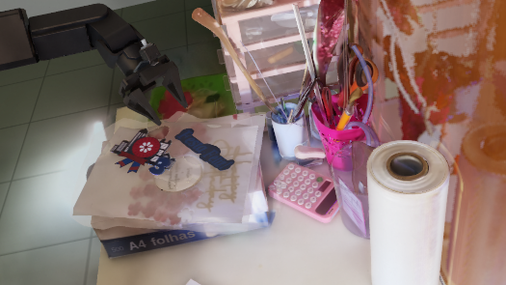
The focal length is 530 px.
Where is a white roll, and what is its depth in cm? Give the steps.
Location: (422, 185)
Edges: (369, 225), (444, 225)
Size in the image = 444 - 369 = 75 px
Physical size ~ 9.6 cm
Depth = focal length * physical size / size in the image = 530 * 9.6 / 75 = 67.8 cm
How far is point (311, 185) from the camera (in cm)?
100.3
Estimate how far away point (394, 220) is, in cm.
67.1
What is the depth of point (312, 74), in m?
0.977
